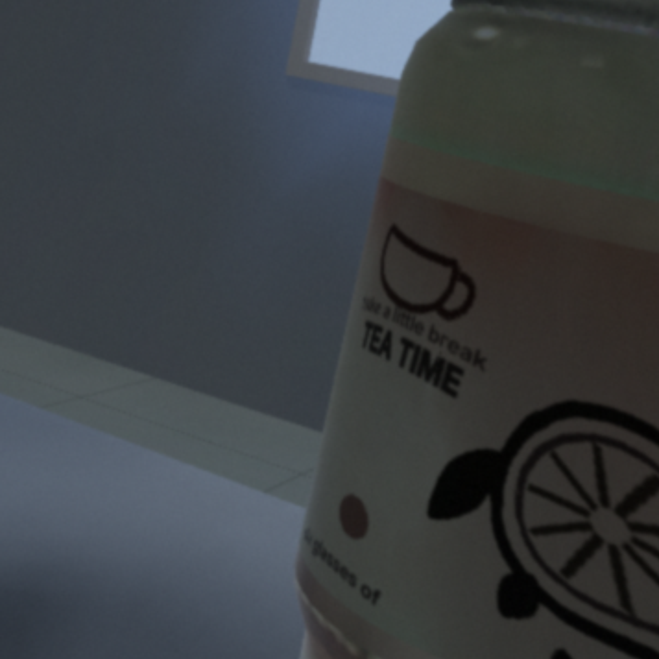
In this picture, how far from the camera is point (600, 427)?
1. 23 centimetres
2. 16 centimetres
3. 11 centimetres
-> 2.
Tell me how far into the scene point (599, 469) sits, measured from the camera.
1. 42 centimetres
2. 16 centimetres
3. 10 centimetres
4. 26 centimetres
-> 2.
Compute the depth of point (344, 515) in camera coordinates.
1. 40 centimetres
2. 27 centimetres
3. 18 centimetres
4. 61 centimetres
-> 3.
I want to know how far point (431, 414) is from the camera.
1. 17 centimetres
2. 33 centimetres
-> 1.
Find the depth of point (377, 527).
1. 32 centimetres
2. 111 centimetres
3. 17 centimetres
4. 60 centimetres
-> 3.
